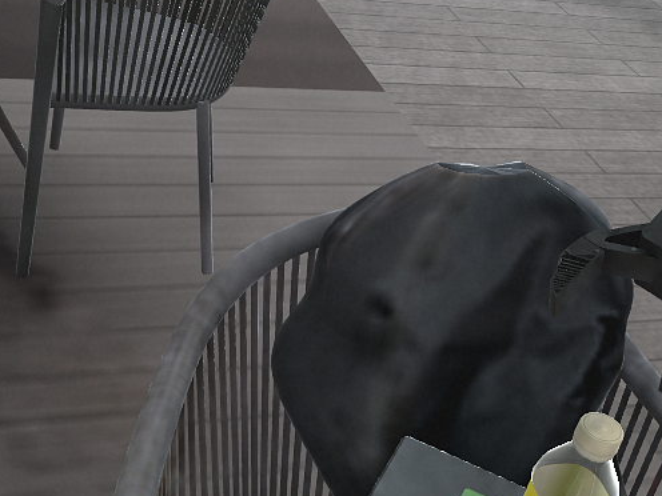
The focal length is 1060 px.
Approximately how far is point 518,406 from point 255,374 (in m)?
0.293

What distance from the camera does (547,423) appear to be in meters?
1.025

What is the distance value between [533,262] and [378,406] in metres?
0.213

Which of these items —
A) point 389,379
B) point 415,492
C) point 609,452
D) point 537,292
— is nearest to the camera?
point 609,452

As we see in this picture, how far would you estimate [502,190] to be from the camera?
1000 millimetres

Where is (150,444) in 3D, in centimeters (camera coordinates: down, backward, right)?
(16.9, -90.9, -15.5)

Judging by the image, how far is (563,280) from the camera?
783mm

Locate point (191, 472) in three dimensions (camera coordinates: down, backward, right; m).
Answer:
(0.236, -1.111, -0.146)

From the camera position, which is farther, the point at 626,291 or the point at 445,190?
the point at 626,291

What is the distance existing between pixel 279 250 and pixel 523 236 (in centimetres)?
25.7

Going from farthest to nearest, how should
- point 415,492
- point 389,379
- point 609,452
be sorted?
point 389,379 > point 415,492 > point 609,452

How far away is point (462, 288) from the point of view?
0.995 m

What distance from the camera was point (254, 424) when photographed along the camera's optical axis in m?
1.159

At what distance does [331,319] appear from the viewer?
100.2 centimetres

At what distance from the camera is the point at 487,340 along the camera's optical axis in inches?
40.31

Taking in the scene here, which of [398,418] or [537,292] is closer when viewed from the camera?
[398,418]

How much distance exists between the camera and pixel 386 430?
0.984 metres

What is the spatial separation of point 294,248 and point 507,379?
0.880 feet

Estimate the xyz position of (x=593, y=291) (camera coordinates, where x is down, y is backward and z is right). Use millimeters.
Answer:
(43, -1053, 263)

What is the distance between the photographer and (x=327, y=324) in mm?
1005

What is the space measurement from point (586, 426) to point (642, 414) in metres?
1.626

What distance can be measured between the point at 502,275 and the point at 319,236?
0.219 m

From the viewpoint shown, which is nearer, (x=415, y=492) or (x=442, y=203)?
(x=415, y=492)
